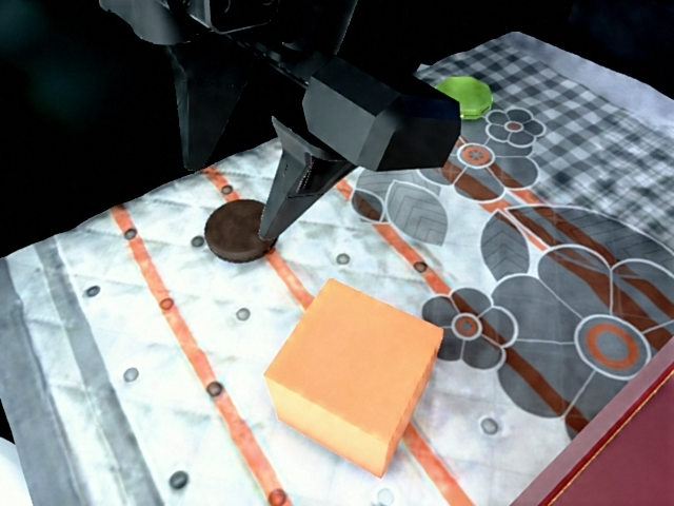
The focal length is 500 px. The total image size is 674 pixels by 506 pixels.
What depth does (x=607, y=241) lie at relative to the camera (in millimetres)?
322

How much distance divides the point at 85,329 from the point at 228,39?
0.18 meters

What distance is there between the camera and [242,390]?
267 mm

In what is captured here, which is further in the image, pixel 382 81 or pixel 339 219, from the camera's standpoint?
pixel 339 219

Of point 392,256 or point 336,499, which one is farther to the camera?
point 392,256

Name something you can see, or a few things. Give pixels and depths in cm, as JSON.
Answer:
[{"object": "dark brown round biscuit", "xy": [238, 225], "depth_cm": 32.1}, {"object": "orange block", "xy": [345, 354], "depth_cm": 21.6}]

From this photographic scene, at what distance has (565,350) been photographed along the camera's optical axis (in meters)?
0.28

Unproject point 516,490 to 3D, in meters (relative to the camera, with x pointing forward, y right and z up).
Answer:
(0.235, 0.084, -0.111)

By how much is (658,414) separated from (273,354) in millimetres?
184

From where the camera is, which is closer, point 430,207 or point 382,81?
point 382,81

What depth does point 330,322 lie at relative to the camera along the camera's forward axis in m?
0.23

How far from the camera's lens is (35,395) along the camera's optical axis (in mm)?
267

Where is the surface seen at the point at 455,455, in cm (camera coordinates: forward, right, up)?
(24.6, 5.8, -9.9)

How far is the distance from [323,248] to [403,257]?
0.168 feet

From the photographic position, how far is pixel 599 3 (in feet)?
1.80

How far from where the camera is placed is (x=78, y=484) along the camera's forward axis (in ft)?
0.79

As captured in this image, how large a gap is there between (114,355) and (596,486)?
24.1cm

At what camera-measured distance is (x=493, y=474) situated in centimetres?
24.1
